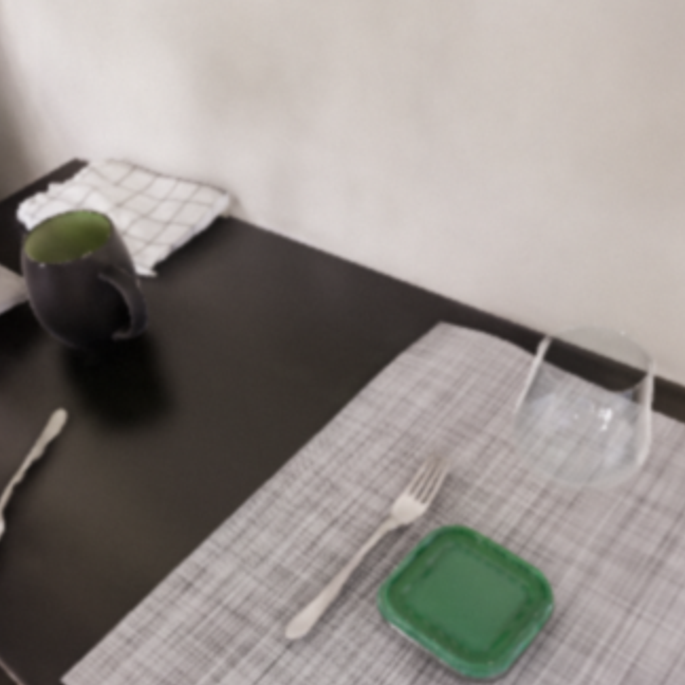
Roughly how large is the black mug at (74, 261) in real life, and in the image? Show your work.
Physical span: about 13.3 cm
Edge pixels: (58, 213), (103, 347)
Apparent span = sqrt((103 - 58)^2 + (347 - 213)^2) = 141 px
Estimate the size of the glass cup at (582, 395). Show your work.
Physical span: about 11.4 cm
Edge pixels: (577, 492), (587, 323)
Apparent span = sqrt((587 - 577)^2 + (492 - 323)^2) = 169 px
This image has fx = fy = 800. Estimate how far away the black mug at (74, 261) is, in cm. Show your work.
Depth = focal length * physical span / apparent span = 800 * 13.3 / 141 = 75.5 cm
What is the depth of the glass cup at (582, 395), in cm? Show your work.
Depth = focal length * physical span / apparent span = 800 * 11.4 / 169 = 54.0 cm
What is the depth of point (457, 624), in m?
0.484
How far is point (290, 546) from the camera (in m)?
0.582
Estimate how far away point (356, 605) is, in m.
0.541
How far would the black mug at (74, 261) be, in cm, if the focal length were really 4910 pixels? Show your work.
Depth = focal length * physical span / apparent span = 4910 * 13.3 / 141 = 463.1 cm
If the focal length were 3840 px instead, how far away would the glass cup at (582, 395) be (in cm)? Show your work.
Depth = focal length * physical span / apparent span = 3840 * 11.4 / 169 = 259.0 cm
